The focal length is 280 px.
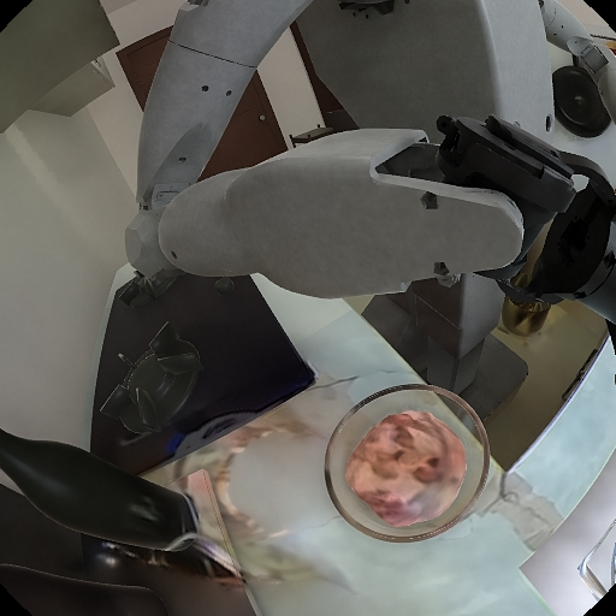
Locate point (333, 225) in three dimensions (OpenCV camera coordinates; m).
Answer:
(0.012, -0.039, 0.130)

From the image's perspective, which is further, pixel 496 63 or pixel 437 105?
pixel 437 105

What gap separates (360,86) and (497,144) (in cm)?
40.8

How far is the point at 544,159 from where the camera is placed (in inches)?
2.93

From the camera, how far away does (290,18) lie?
185 mm

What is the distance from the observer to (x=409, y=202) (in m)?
0.099

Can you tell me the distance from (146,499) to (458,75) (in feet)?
1.782

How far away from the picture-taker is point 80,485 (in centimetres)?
13.9

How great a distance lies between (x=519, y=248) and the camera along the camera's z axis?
0.268ft

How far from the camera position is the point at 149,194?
33.5 centimetres

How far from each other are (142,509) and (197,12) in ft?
1.534

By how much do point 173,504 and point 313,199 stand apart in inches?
12.43

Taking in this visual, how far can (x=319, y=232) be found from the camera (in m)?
0.139

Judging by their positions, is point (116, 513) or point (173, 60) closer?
point (116, 513)

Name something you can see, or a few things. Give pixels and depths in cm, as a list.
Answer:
- raw meat (420,466): 22.0 cm

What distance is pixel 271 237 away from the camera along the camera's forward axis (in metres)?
0.165

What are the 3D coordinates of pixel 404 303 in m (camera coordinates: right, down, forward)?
(0.278, -0.012, 0.787)

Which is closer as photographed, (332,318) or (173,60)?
(173,60)
